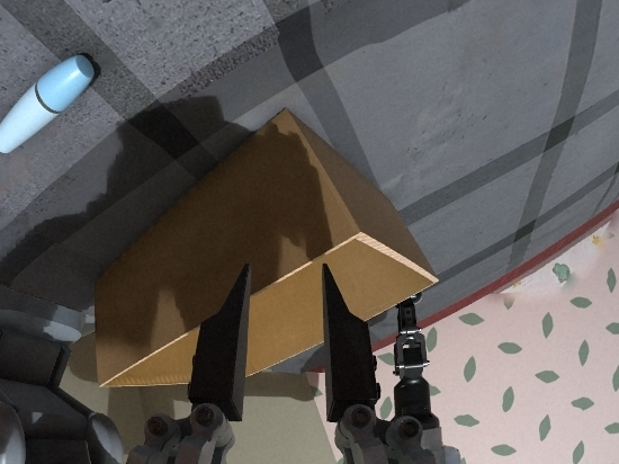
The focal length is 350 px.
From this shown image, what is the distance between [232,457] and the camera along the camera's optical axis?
4.023 ft

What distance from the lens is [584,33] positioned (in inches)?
10.53

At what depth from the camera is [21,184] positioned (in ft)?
0.70

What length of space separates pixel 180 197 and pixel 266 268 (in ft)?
0.43

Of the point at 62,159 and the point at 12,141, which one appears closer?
the point at 12,141

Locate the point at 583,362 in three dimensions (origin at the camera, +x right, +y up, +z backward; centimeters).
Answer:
(94.9, -44.8, -90.3)

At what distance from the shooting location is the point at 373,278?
1.316ft

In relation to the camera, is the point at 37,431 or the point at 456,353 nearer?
the point at 37,431

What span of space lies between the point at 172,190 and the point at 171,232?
0.04 metres

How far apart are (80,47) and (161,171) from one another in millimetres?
124

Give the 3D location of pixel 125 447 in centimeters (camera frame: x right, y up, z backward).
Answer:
(-81.9, -98.1, -123.3)

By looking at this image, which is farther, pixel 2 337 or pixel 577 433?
pixel 577 433

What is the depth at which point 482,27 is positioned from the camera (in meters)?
0.24

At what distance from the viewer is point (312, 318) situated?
0.43 metres

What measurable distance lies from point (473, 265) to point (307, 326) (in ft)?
1.51

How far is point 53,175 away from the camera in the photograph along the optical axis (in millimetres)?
221

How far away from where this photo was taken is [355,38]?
231 millimetres
